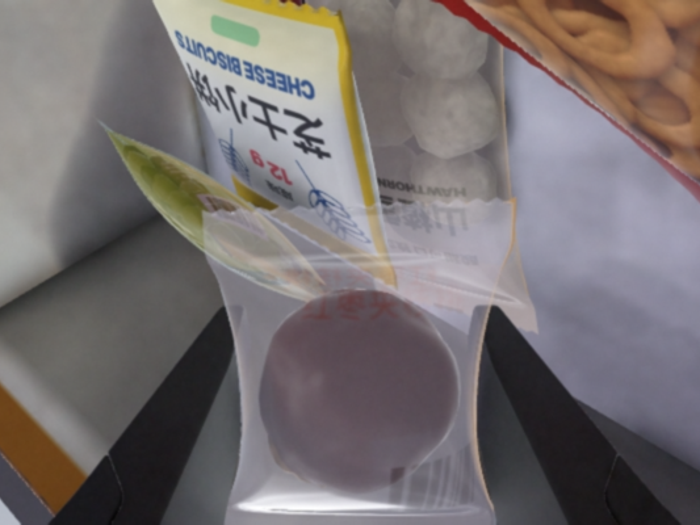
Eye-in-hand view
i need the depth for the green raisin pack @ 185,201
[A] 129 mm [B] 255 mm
A
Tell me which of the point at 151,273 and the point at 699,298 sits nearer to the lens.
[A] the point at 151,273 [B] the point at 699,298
B
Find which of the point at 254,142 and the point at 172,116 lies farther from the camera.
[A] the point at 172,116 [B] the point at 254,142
A
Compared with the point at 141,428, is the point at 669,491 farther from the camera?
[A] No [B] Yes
B
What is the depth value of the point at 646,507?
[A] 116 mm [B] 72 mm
B
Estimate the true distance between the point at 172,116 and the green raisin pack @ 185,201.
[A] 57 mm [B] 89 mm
B
